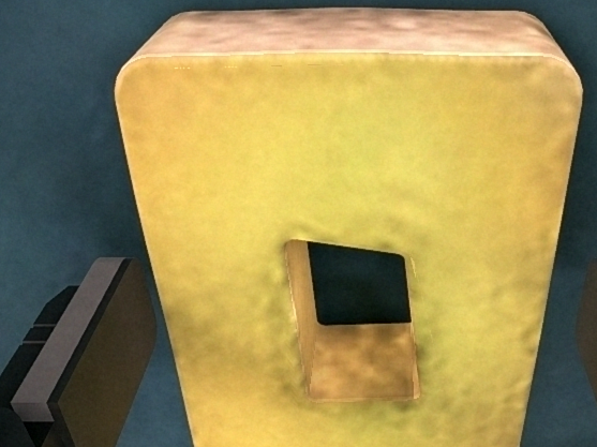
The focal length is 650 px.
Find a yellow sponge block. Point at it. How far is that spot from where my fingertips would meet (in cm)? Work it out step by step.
Where the fingertips would meet: at (366, 275), depth: about 13.3 cm
Yellow sponge block: at (360, 103), depth: about 9.6 cm
Ahead = object depth - fingertip depth = 9.6 - 13.3 = -3.7 cm
Right of the fingertips: about 0.0 cm
Down from the fingertips: about -2.7 cm
Distance = sqrt(ahead^2 + right^2 + down^2) = sqrt((-3.7)^2 + 0.0^2 + (-2.7)^2) = 4.6 cm
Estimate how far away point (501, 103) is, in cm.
9.5
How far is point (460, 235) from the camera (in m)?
0.108
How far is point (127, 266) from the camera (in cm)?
11.8
